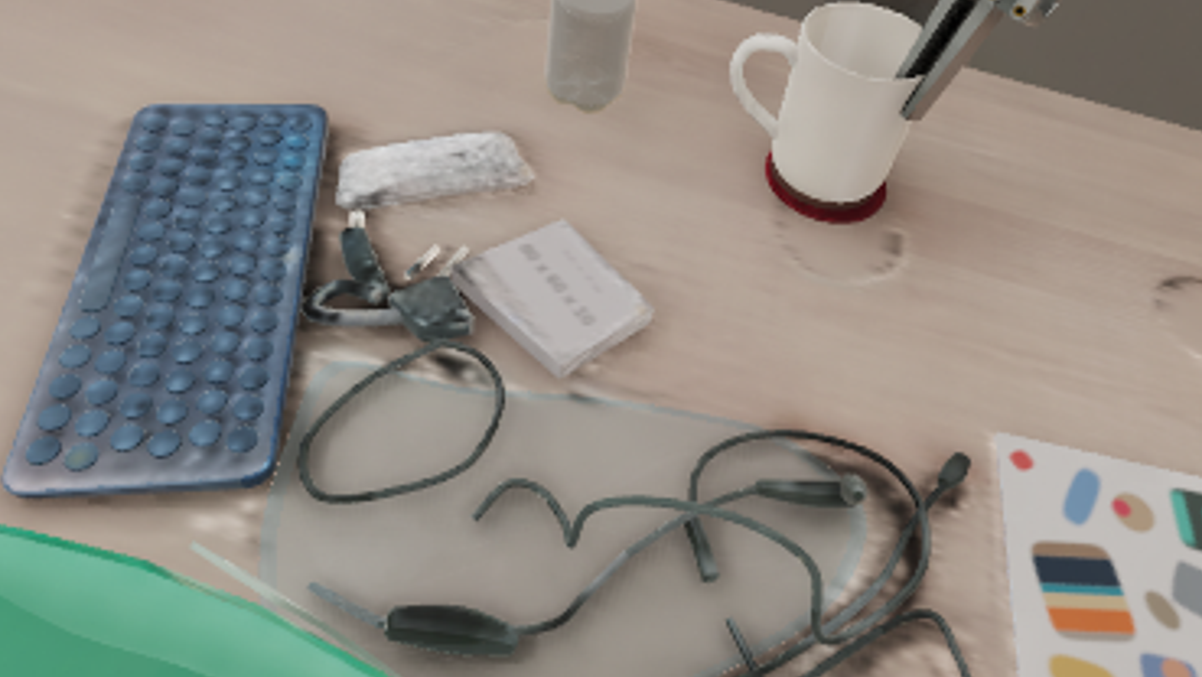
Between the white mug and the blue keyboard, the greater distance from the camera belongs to the white mug.
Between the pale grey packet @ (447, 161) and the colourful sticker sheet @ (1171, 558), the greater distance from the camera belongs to the pale grey packet.
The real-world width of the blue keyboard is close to 121 mm.
